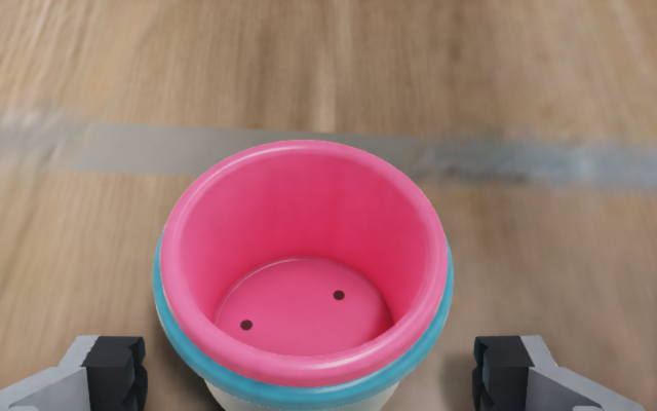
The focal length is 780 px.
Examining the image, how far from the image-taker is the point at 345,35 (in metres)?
0.282

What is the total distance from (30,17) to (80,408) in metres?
0.170

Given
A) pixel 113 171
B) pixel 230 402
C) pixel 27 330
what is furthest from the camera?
pixel 113 171

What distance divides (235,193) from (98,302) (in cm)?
5.4

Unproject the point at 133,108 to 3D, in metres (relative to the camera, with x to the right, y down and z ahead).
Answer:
(-0.064, -0.032, 0.255)

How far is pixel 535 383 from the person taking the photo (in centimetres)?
16.3

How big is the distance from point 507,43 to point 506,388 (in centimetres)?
15.3

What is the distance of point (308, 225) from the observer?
204 mm

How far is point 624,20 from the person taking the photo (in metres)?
0.292

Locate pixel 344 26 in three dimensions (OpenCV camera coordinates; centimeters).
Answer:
(0.6, -6.5, 28.5)

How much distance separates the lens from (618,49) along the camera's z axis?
282 mm

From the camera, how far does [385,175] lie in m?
0.181

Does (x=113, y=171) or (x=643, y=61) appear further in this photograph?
(x=643, y=61)

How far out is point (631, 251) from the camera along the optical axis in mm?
226

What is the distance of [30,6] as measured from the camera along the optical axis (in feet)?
0.937

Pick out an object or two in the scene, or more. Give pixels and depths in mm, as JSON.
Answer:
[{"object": "pink cup", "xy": [317, 277], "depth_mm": 209}]

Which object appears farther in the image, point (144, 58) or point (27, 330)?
point (144, 58)

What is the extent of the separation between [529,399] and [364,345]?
1.58 inches
